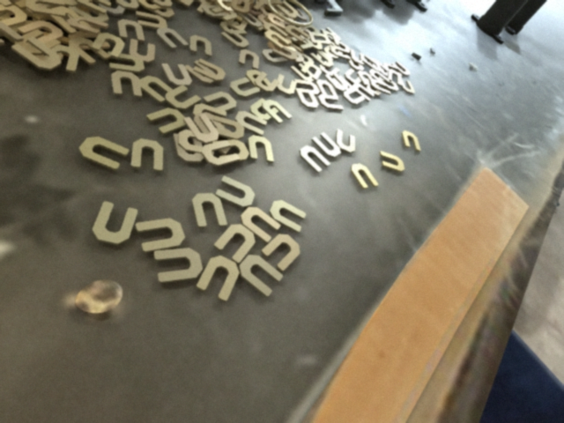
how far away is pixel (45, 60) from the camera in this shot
12.0 cm
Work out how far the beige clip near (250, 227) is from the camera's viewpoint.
11.6 cm
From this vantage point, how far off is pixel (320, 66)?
19.1 cm
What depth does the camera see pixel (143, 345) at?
8.7 cm
